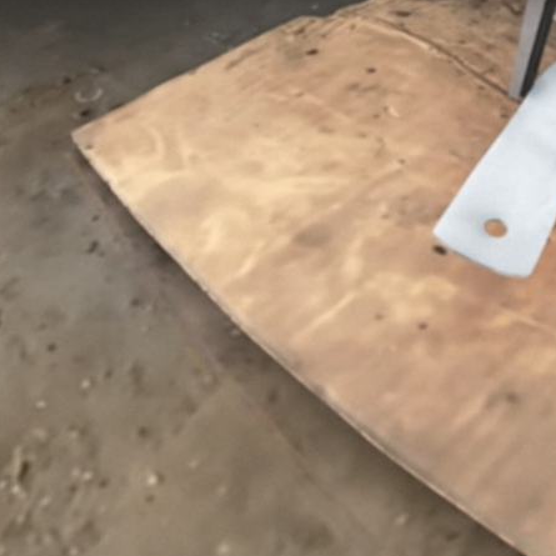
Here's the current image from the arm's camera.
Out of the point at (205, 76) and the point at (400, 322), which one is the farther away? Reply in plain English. It would be the point at (205, 76).
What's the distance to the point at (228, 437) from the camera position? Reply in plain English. It's 229 mm away.
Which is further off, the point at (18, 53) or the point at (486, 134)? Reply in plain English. The point at (18, 53) is the more distant one.
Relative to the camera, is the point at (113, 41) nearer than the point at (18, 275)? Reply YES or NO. NO
